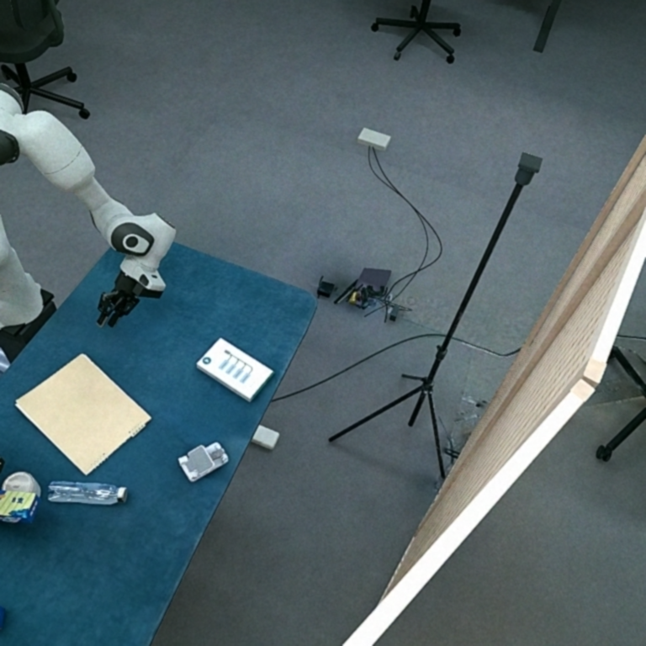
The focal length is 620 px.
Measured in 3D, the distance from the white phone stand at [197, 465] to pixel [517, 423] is 0.84 metres.
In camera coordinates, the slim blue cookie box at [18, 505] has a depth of 1.34 metres.
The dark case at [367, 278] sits 2.97 metres from the camera.
